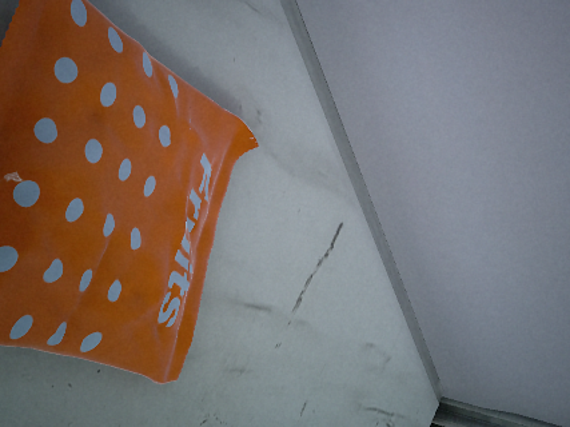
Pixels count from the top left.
From the lens, the orange snack bag at (44, 166) is about 259 millimetres away.
Between point (176, 220) and point (22, 192), the one lying at greater depth is point (176, 220).
The distance separating point (403, 111) and the orange snack bag at (44, 166) is roughly 259 millimetres.
As for point (403, 111) and point (119, 128), the farther away is point (403, 111).
The camera sees point (143, 214) at a depth of 313 millimetres.
